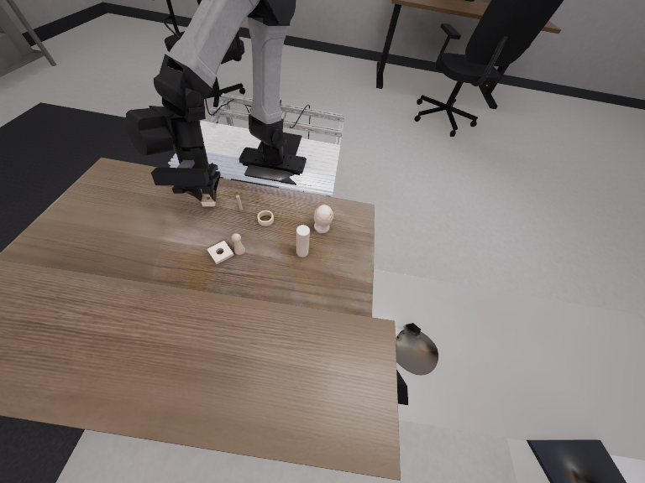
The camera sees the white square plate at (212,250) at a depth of 568 mm.
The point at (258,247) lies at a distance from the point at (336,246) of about 192 mm.
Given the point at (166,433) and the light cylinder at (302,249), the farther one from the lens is the light cylinder at (302,249).
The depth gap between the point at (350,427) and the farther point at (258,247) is 288 mm.
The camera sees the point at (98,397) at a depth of 298 mm.
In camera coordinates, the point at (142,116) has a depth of 411 mm.
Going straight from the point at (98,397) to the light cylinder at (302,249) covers 389 mm.
